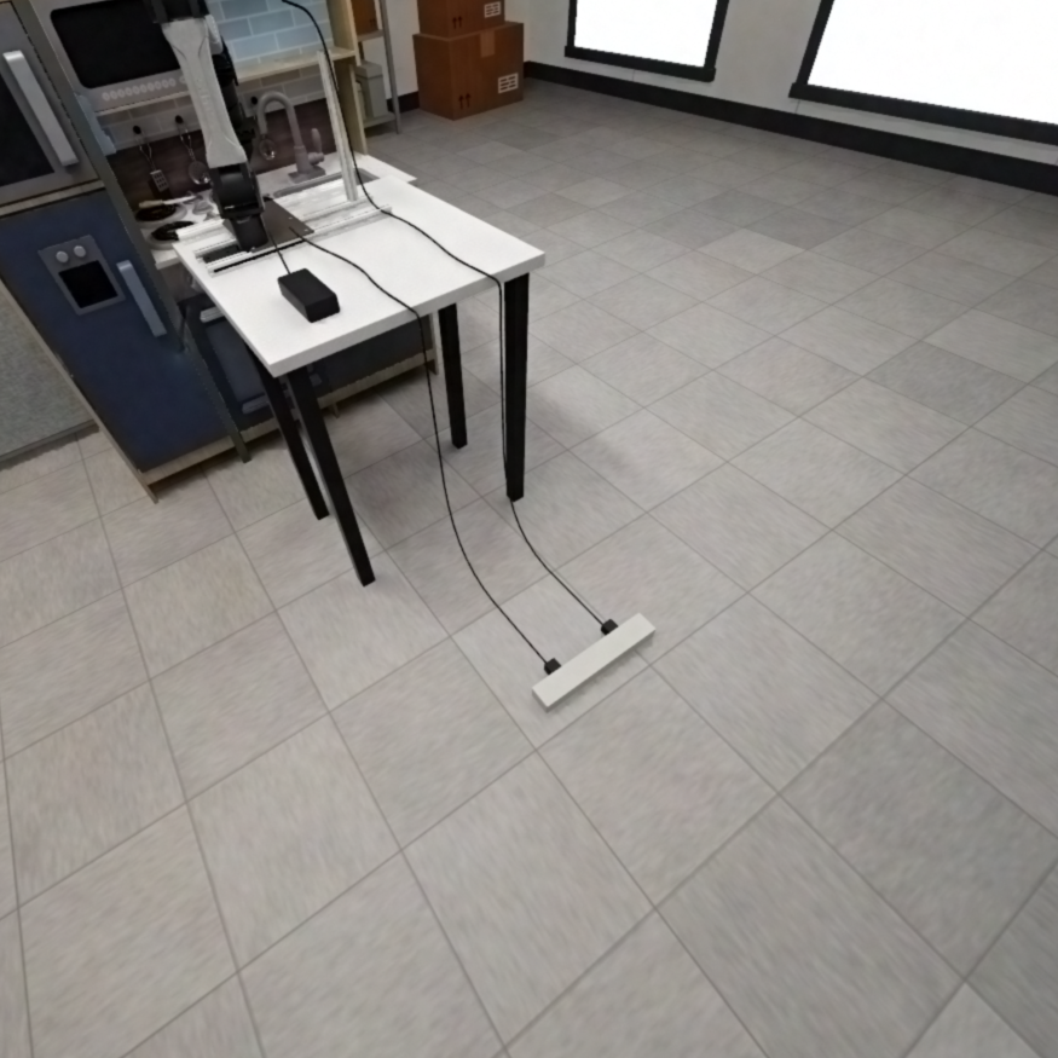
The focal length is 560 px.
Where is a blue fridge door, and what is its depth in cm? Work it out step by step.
Position in the image: (70, 273)
Endpoints: (37, 208), (164, 462)
Apparent size = √((164 − 37)² + (462 − 208)²) = 284 px
Real size ≈ 63.3 cm
Depth = focal length × real size / apparent size = 560 × 63.3 / 284 = 124.8 cm
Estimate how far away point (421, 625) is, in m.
1.280
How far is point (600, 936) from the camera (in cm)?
88.5
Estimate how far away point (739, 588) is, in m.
1.271
